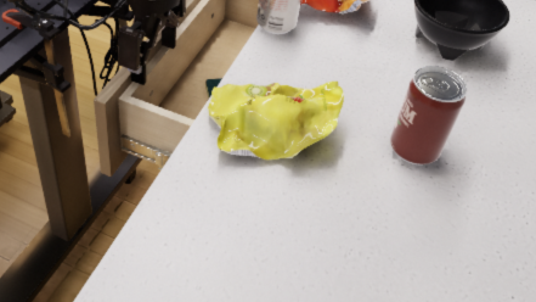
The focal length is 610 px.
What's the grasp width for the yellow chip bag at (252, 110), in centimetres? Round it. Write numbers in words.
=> nine centimetres
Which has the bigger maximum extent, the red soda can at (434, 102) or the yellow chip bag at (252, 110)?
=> the yellow chip bag
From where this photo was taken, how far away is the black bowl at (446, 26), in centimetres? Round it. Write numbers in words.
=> seventy-nine centimetres
